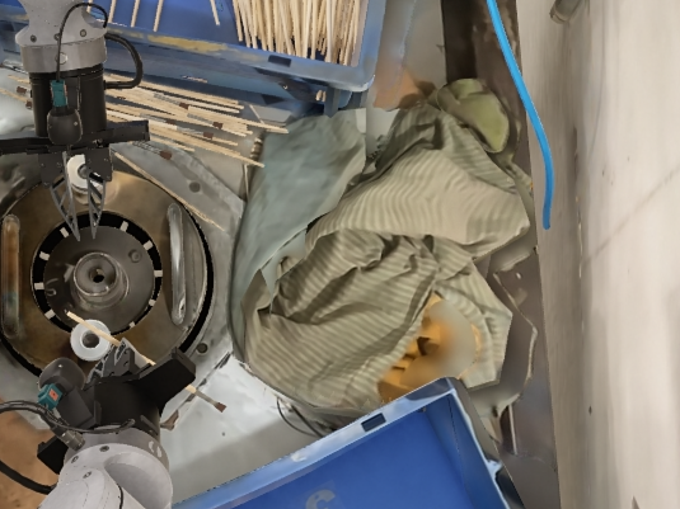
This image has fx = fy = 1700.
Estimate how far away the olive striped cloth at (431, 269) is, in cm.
173.3
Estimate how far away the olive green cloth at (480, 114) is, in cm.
180.5
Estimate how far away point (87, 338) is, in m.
1.615
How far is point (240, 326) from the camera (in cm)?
170.7
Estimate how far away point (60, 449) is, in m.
1.297
